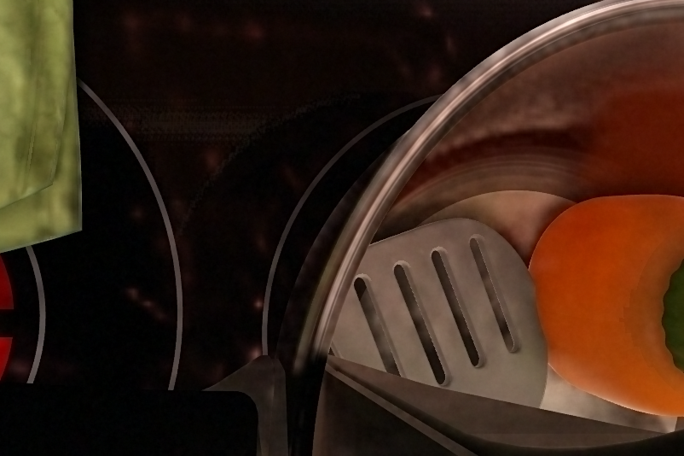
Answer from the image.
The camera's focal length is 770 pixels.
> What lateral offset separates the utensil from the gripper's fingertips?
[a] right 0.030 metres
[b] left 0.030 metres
a
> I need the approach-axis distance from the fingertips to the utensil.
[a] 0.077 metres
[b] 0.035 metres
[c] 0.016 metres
b
